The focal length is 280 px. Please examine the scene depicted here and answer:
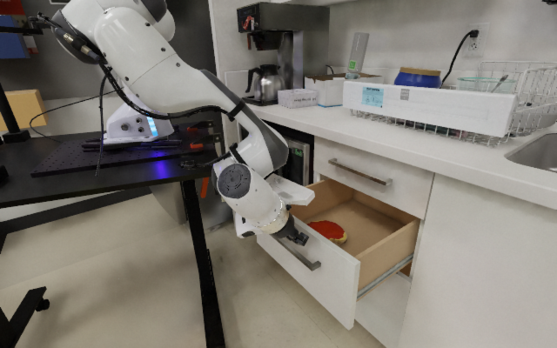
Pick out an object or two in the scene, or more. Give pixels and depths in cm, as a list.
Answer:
- brew funnel (263, 44): 133.7 cm
- clear bottle (363, 40): 125.0 cm
- steel coffee carafe (271, 81): 139.3 cm
- dish rack (415, 102): 83.9 cm

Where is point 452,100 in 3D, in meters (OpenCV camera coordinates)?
(0.468, -0.197, 0.746)

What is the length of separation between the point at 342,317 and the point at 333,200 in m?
0.53

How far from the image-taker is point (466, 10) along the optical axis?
1.07 meters

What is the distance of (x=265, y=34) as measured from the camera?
1.30 m

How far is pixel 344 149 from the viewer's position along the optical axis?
952mm

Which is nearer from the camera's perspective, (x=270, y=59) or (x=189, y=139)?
(x=189, y=139)

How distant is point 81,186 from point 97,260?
4.051ft

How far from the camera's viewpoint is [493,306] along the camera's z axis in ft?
2.23

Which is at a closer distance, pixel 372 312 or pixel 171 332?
pixel 372 312

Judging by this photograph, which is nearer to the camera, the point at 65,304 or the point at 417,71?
the point at 417,71

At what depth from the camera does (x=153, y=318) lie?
4.200 feet

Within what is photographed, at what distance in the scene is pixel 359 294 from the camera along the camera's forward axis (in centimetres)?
75.6

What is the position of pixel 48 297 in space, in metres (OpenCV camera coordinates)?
(-1.168, 0.629, 1.412)

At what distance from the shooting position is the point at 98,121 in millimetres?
2050

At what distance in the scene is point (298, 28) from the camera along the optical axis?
4.379 feet

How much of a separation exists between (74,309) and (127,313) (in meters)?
0.28

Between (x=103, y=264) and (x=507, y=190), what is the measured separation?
6.231ft
